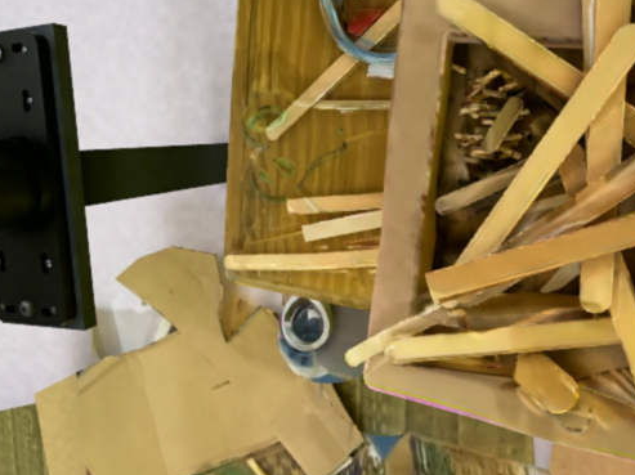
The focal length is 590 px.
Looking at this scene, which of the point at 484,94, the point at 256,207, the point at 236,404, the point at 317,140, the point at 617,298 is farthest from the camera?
the point at 236,404

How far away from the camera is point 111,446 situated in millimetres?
753

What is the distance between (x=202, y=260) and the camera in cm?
64.7

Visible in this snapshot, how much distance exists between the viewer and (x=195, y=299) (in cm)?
66.5

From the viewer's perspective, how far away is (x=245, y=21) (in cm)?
34.3

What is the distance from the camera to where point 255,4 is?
339 millimetres

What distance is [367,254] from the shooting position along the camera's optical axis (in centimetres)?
33.7

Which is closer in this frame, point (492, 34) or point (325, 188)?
point (492, 34)

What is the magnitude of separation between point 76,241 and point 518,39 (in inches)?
12.71

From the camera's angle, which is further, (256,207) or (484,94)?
(256,207)

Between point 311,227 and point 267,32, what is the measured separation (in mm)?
117

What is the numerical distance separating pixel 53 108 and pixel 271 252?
179mm

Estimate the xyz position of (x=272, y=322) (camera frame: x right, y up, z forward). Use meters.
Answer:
(-0.051, -0.096, 0.670)

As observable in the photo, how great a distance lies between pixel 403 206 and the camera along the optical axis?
225 millimetres

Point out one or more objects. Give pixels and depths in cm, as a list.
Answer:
- large brown cardboard offcut (204, 379): 70.8 cm

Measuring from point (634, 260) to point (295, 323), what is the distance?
0.344m

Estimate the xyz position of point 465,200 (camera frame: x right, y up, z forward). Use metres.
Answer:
(0.057, 0.014, 0.224)

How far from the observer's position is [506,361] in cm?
23.9
